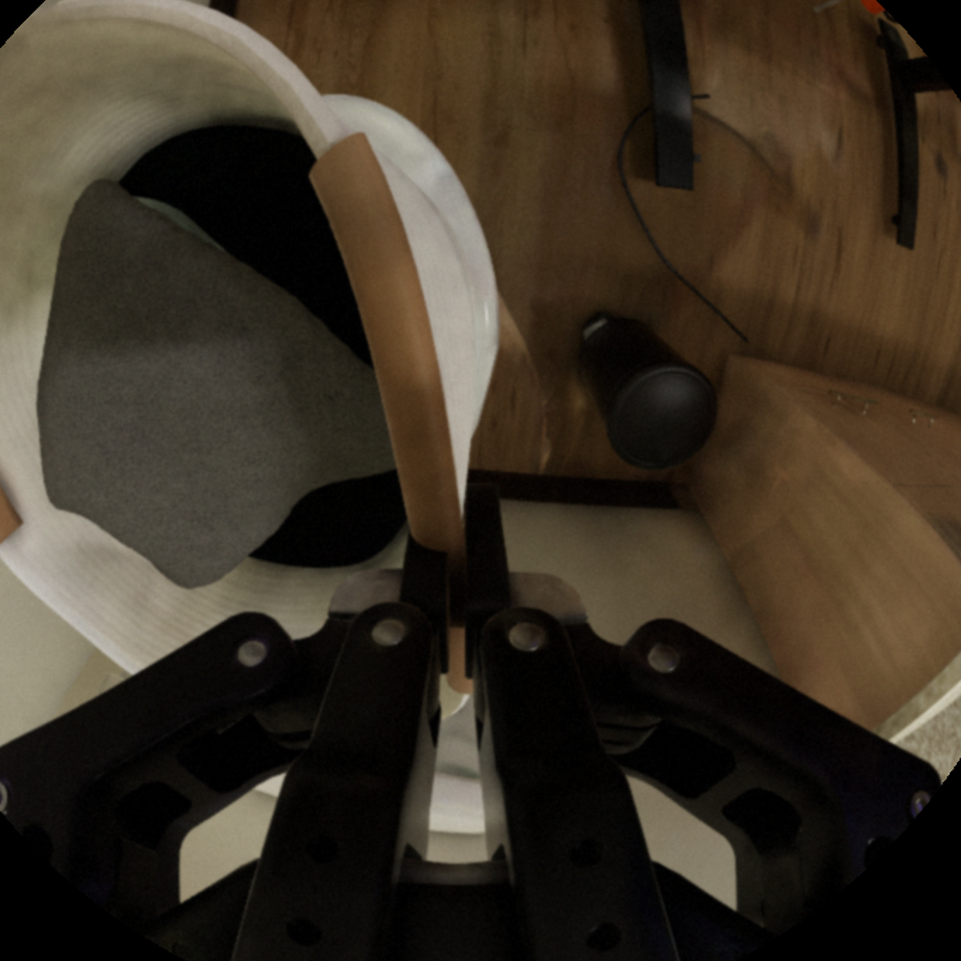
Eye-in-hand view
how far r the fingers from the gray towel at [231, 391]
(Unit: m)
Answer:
0.129 metres
